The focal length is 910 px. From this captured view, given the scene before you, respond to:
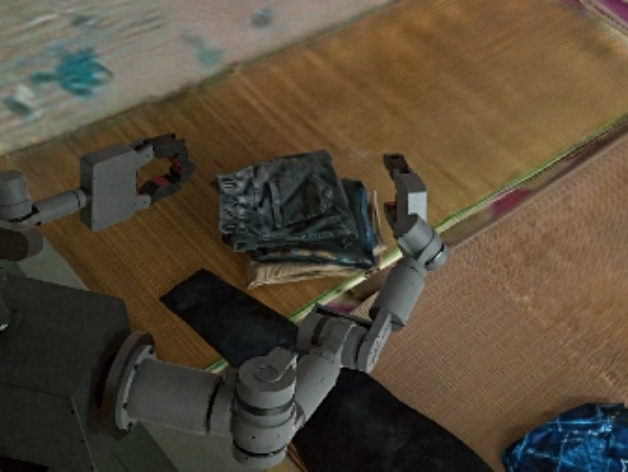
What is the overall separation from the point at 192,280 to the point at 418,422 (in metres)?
0.635

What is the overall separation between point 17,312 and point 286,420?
1.397ft

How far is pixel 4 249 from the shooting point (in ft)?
4.188

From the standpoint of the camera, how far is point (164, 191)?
84.34 inches

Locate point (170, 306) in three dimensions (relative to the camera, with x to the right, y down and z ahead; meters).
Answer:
(-0.326, 0.163, 2.147)

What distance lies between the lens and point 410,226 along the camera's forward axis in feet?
5.783

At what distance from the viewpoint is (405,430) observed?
6.427 feet

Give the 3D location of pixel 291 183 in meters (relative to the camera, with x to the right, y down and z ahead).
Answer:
(-0.054, -0.130, 2.284)

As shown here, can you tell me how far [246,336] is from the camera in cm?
209.7

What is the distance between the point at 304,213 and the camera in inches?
88.02

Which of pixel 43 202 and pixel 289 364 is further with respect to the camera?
pixel 43 202

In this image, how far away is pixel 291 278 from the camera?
221.0cm

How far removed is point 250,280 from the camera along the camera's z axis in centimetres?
218.1

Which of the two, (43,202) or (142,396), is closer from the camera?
(142,396)

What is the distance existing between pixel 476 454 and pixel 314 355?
1.783ft

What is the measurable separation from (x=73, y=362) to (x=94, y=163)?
68.1 centimetres

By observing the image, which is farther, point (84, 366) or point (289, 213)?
point (289, 213)
